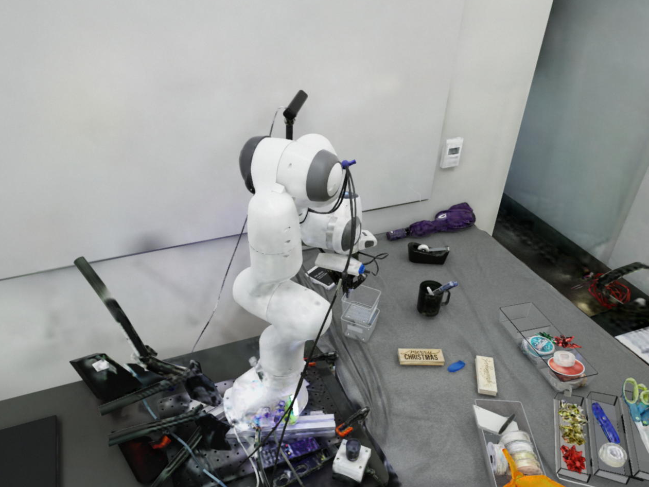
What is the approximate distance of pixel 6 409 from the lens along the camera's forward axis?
1.425 m

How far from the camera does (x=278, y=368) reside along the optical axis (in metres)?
1.280

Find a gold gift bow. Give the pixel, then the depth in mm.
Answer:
[571,437], 1382 mm

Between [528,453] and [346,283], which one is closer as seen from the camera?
[528,453]

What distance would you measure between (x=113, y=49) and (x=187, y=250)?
0.719 m

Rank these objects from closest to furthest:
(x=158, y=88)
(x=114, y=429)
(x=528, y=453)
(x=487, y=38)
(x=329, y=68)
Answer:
(x=528, y=453), (x=114, y=429), (x=158, y=88), (x=329, y=68), (x=487, y=38)

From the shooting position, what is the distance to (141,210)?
5.723ft

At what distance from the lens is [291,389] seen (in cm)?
132.2

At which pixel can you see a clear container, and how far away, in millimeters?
[357,301], 1716 millimeters

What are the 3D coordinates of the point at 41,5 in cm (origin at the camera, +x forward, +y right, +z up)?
(133.8, -71.7, 60.3)

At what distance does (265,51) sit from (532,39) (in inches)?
41.64

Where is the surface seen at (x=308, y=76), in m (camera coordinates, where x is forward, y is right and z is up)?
(1.725, -0.054, 0.543)

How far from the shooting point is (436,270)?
2031 mm

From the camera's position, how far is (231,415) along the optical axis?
53.18 inches

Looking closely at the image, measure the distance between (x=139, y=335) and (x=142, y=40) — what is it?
1088mm

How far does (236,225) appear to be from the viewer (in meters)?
1.921

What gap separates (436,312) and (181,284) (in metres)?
0.931

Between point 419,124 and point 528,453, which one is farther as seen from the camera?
point 419,124

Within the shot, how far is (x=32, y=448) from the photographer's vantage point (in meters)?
1.306

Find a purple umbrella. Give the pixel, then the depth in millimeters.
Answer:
(424,227), 2192 millimeters

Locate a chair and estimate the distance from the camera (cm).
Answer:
(638, 316), 226.2 cm
